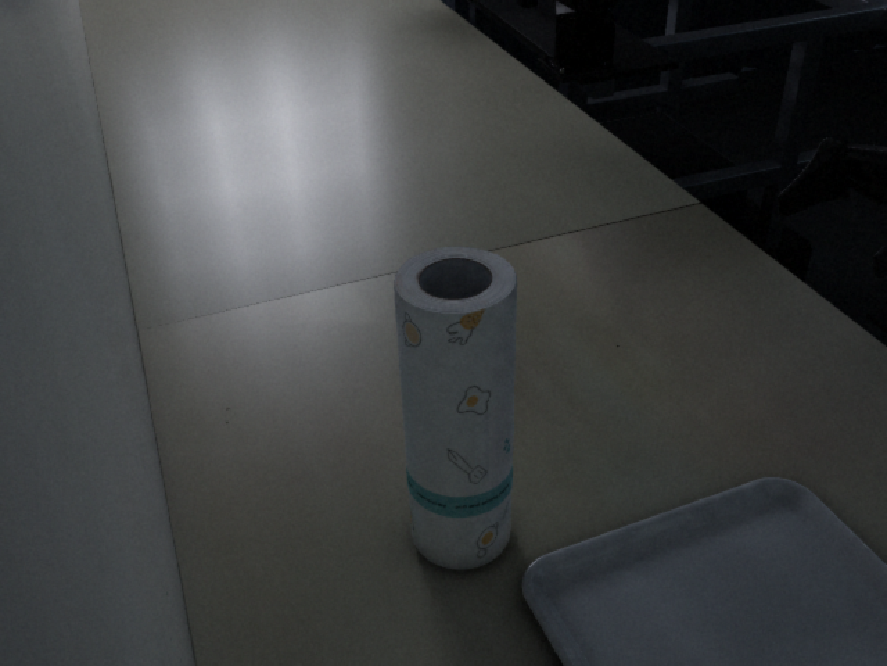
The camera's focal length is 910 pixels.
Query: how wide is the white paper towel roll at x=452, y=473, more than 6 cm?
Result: Yep.
